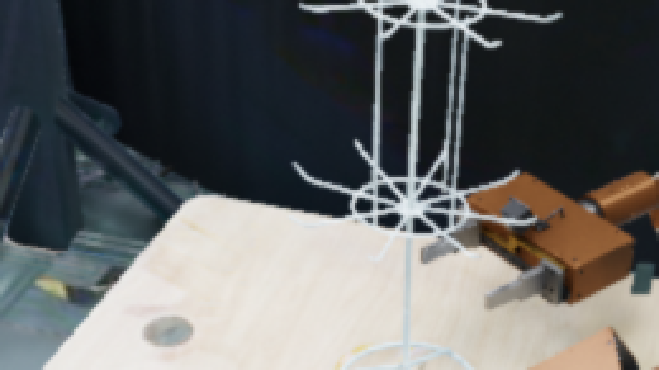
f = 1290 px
Could you estimate how far the white wire hook stand near x=409, y=206 is from the camera, in feet? No need to be exact. Tell me briefly.

That's 4 ft.

Could you estimate how far the spot at pixel x=414, y=117 is from the camera, in feet? No need to be exact. Tell me briefly.

That's 4 ft.

Could you estimate how far the spot at pixel x=594, y=204 is from the camera, in feet? No need to be exact. Tell me briefly.

That's 4 ft.

Could you estimate how far the spot at pixel x=558, y=368 is from the camera, in feet? No need to be exact. Tell me briefly.

That's 3 ft.

Could you estimate how far the spot at pixel x=432, y=3 is from the camera, in feet? No need to be exact. Tell me briefly.

That's 3 ft.

Could you estimate how far the spot at pixel x=657, y=198 is from the camera, in feet? No need to be exact. Tell me briefly.

That's 4 ft.

What's the distance to the spot at pixel x=531, y=188 from the camera position, in feet? No need to be exact. Tell me briefly.

Looks like 4 ft.

How much distance separates the camera from the spot at pixel x=482, y=198, in feet? No need to be exact. Tell me briefly.

About 4 ft from the camera.

